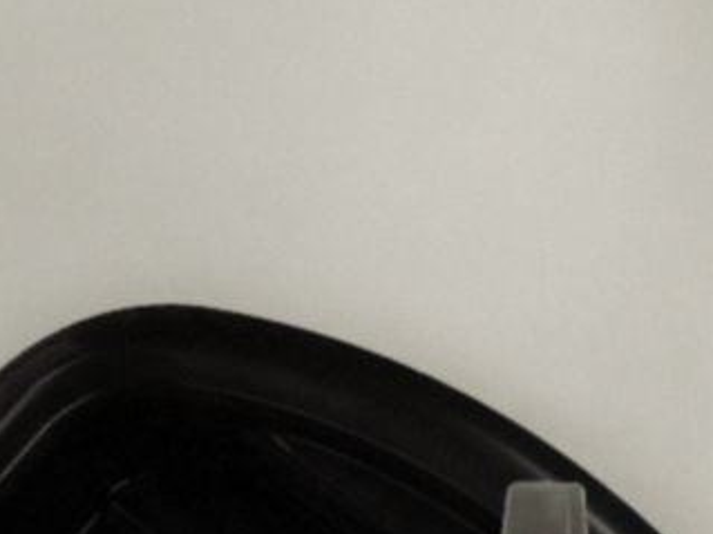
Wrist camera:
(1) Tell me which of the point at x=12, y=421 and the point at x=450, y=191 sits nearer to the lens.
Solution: point at x=12, y=421
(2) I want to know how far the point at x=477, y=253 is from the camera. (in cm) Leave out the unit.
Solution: 30.3
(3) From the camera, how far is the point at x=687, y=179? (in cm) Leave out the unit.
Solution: 30.4
